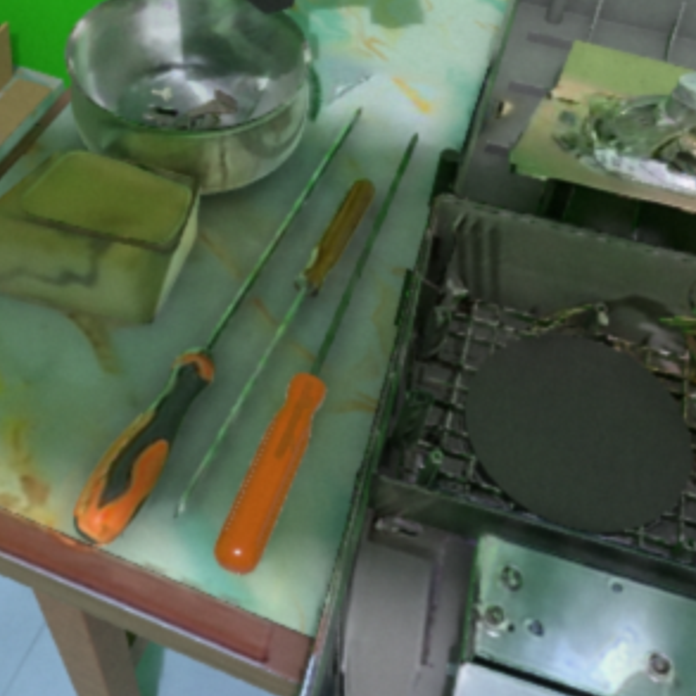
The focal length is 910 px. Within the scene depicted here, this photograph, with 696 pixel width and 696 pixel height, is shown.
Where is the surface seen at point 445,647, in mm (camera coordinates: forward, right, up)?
(342, 34, -106)

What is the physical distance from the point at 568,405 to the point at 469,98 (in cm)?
21.7

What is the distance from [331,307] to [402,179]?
0.098 meters

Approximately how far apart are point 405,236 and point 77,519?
0.215 m

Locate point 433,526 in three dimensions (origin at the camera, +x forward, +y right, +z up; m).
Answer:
(0.367, 0.033, -0.069)

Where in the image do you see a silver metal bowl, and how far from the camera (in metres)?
(233, 39), 0.508 metres

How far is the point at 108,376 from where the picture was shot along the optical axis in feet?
1.298

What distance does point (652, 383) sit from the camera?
16.25 inches

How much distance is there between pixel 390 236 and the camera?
0.461 m

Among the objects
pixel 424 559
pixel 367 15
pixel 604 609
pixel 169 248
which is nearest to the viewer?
pixel 604 609

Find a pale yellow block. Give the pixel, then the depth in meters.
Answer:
[117,269], 0.404 meters

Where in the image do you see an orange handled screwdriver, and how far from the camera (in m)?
[250,507], 0.350 m

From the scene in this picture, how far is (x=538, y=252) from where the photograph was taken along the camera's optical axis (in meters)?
0.416

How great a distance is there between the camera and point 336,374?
40.9cm

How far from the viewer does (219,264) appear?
438mm

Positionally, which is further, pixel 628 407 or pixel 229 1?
pixel 229 1

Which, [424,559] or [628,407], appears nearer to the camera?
[424,559]

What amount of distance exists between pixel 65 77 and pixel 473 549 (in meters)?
1.144

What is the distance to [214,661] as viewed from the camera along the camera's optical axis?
1.147 ft

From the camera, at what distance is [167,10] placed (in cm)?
49.4
